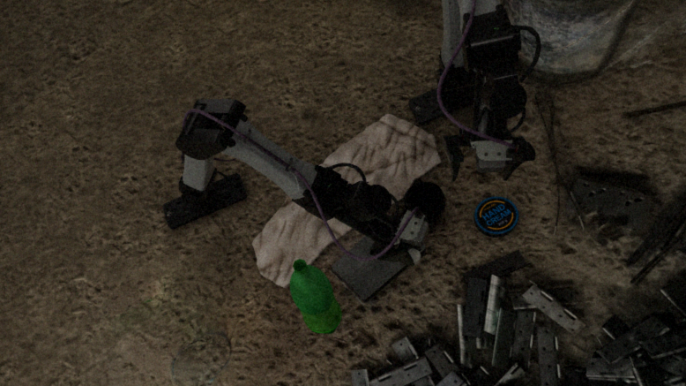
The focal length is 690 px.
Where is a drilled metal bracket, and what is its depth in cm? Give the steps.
Pixel: (629, 216)
Endpoints: (601, 237), (614, 183)
Size in pixels = √((614 - 601)² + (237 - 183)²) = 56 px
True size ≈ 11.6 cm
Distance = focal length · true size / size in pixels = 690 · 11.6 / 56 = 142.9 cm
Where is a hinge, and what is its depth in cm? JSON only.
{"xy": [653, 348], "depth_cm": 122.9}
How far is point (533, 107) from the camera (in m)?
1.52
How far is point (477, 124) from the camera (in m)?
1.16
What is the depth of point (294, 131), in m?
1.65
